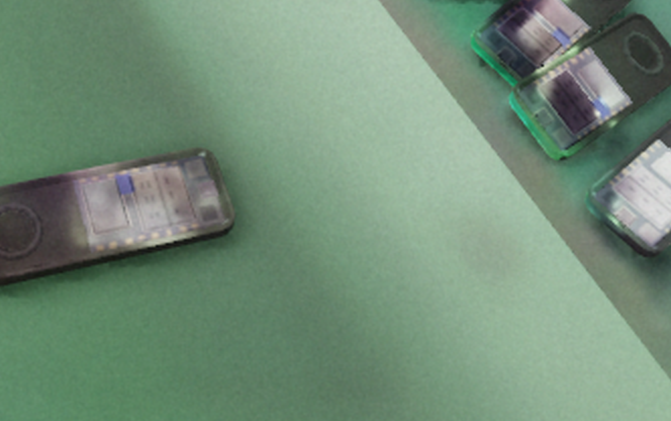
Where along the depth axis is the point at (x=134, y=100), counting from the camera? Use centimetres. Round it. Leave out the unit. 49
depth from camera for the point at (x=546, y=55)
Use centimetres. Round it. Leave out the unit. 53
How far back from the lens is the point at (x=31, y=90)? Use centimetres. Round it. Leave out the unit. 49
Estimate the camera's range to the point at (x=607, y=112). Use centimetres. Round it. Leave out the unit. 52
Depth ordering question: the point at (x=609, y=45) in front of the point at (x=526, y=284) relative to the camera? no
At what distance from the camera does the point at (x=91, y=81) appear? Use centimetres. Round it. Leave out the unit. 49
